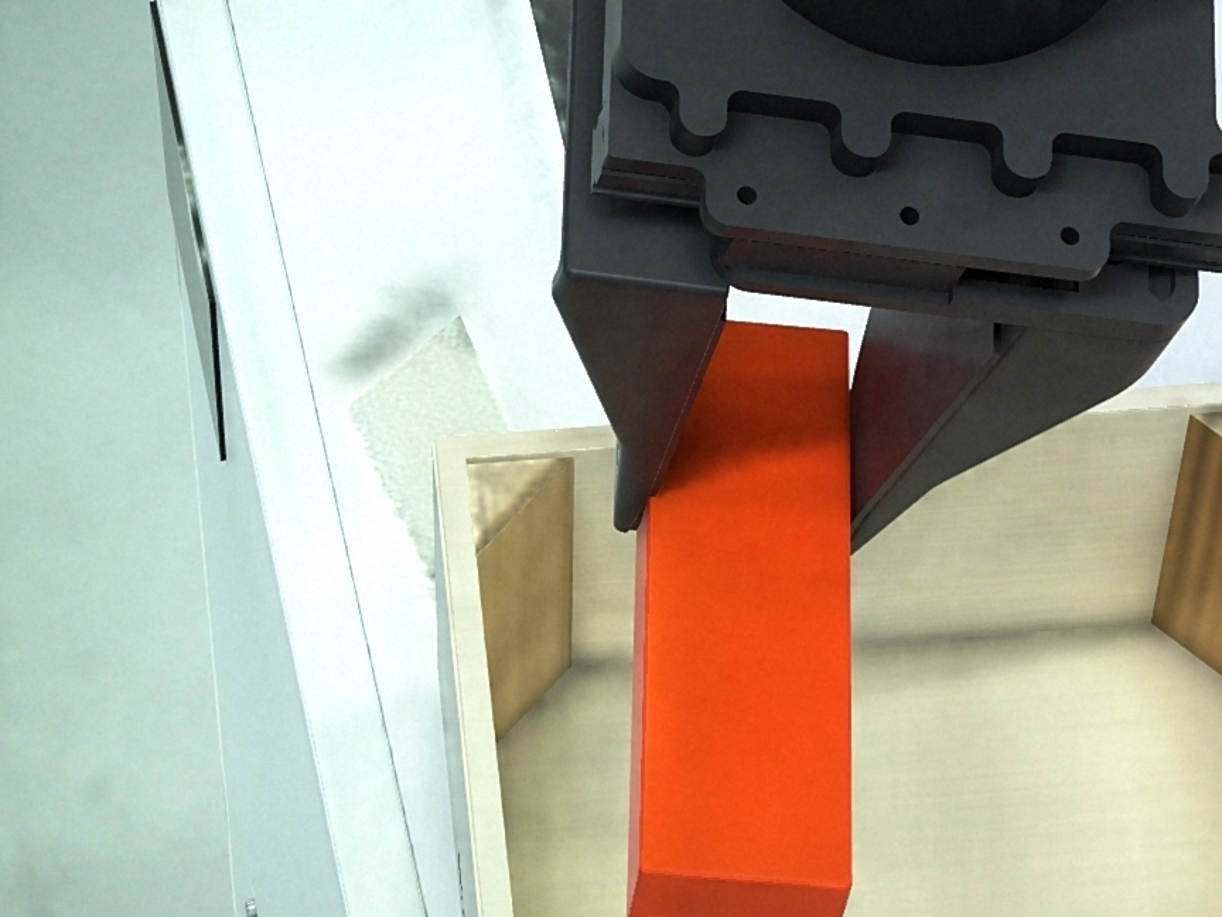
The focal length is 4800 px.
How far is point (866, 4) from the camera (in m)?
0.566
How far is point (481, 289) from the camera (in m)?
0.797
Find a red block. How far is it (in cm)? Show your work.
Pixel: (727, 859)
Edge pixels: (633, 629), (851, 635)
Apparent span = sqrt((851 - 633)^2 + (635 - 629)^2) = 218 px
Actual span ≈ 2.9 cm
Distance from the camera = focal length * actual span / apparent span = 4800 * 2.9 / 218 = 63.9 cm
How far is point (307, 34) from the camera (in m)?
0.828
